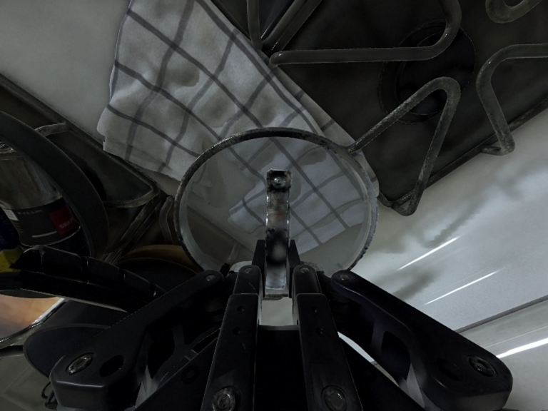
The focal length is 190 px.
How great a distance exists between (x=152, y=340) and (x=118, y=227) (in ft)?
0.916

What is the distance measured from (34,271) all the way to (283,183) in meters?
0.131

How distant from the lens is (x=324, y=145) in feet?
0.417

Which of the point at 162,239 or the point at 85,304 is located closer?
the point at 85,304

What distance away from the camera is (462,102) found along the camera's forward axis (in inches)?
7.81

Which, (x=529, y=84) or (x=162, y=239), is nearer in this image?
(x=529, y=84)

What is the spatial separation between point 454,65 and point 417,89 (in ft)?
0.102

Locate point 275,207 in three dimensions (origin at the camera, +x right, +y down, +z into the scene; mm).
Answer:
(1, 1, 129)

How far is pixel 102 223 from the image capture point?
0.611ft

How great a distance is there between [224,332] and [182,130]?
0.194 m

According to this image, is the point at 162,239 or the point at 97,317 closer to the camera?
the point at 97,317

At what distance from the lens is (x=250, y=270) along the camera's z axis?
10.0 centimetres

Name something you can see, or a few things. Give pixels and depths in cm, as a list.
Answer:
- grate (449,83): 14.8 cm
- black frying pan (45,153): 14.9 cm

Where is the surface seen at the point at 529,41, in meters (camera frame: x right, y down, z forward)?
(0.230, -0.148, 0.174)

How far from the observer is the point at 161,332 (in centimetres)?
7.2

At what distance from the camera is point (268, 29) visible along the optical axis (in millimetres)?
167

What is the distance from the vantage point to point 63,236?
187 millimetres

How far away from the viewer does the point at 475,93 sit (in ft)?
0.638
